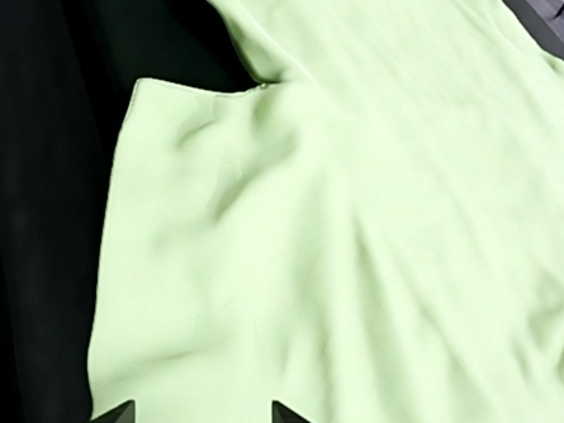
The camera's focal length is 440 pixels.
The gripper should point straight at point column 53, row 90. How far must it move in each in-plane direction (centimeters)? left 11.0 cm / up 12.6 cm
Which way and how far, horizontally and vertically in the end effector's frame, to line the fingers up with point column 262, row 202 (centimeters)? right 2.2 cm / up 4.8 cm
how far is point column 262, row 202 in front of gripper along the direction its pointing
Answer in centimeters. approx. 8.1 cm
